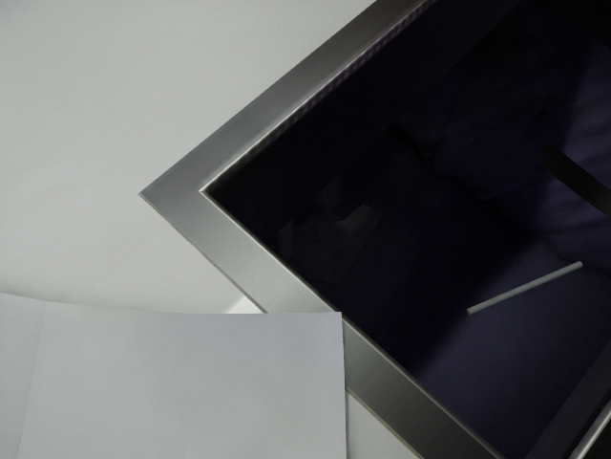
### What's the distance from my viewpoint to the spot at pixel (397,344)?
23.3 inches

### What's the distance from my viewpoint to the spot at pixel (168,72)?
10.4 inches

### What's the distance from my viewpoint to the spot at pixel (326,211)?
25.8 inches

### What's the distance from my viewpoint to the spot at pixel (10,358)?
7.9 inches

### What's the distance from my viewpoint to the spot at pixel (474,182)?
25.9 inches

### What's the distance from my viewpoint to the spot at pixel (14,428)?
7.6 inches

